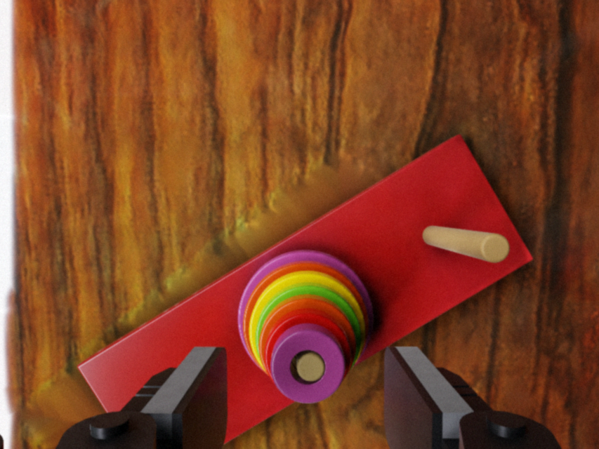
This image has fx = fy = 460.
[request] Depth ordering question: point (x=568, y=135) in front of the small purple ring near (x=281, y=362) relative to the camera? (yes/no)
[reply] no
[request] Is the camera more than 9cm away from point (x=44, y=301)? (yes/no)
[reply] yes
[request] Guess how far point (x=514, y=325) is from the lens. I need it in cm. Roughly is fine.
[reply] approx. 20cm
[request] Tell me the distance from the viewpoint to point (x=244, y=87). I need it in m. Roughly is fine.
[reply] approx. 0.19m
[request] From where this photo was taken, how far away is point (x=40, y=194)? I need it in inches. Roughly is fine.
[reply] approx. 8in
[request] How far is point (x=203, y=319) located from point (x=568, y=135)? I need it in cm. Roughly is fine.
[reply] approx. 17cm
